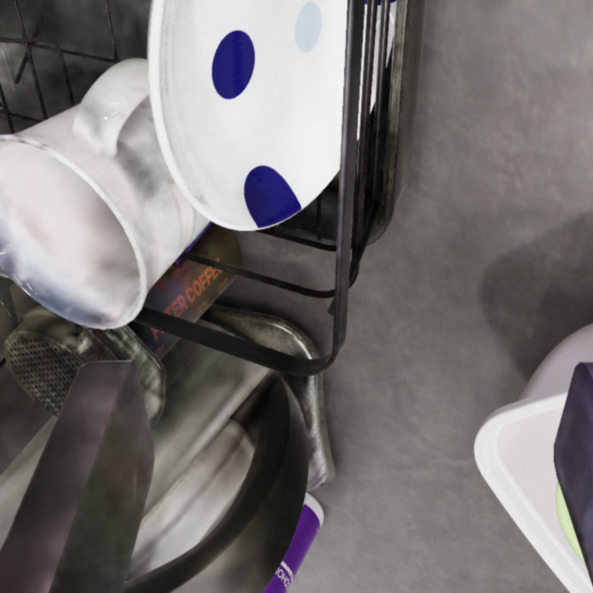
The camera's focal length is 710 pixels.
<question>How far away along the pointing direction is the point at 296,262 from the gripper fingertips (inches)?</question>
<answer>About 11.1 in along the axis.</answer>
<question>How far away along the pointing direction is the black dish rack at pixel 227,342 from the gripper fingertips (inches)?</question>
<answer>About 6.4 in along the axis.</answer>
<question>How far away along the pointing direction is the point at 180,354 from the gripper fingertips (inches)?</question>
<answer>About 10.1 in along the axis.</answer>
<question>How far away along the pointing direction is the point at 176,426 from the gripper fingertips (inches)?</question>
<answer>About 8.1 in along the axis.</answer>
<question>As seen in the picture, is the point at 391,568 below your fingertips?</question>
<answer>Yes.</answer>
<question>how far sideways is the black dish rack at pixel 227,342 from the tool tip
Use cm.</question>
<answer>It comes to 4.9 cm to the left.</answer>
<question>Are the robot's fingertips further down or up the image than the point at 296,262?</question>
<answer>In the image, the robot's fingertips appear further down.</answer>
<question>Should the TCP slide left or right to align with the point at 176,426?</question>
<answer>Easy: left.</answer>
